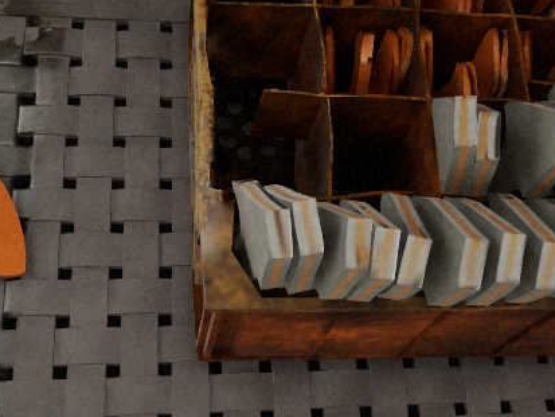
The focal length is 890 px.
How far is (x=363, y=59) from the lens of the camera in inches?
23.14

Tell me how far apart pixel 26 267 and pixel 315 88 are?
0.227m

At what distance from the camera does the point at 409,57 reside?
591mm

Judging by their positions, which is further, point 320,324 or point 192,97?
point 192,97

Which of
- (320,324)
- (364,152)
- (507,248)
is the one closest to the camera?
(507,248)

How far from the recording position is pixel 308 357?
58.6cm

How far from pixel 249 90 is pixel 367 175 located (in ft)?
0.365

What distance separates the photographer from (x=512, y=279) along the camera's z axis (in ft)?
1.446

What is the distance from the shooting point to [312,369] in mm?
613

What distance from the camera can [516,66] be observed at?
588mm

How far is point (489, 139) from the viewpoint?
0.478m

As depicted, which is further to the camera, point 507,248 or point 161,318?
point 161,318

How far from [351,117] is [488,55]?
0.111 m

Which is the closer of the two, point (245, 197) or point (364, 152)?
point (245, 197)

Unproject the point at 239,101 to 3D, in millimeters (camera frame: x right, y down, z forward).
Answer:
(-28, -81, 675)

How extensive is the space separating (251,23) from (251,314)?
0.200m

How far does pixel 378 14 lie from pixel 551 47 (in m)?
0.138

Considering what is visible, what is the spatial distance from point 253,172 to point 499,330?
209 millimetres

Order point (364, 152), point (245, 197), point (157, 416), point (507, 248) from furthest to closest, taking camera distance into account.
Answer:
point (364, 152)
point (157, 416)
point (245, 197)
point (507, 248)

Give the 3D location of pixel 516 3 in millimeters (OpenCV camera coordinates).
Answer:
(191, -164, 700)

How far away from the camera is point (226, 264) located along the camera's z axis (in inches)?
19.33

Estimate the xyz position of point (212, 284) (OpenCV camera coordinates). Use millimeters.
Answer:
(-35, 41, 485)

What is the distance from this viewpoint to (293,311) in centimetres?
49.2
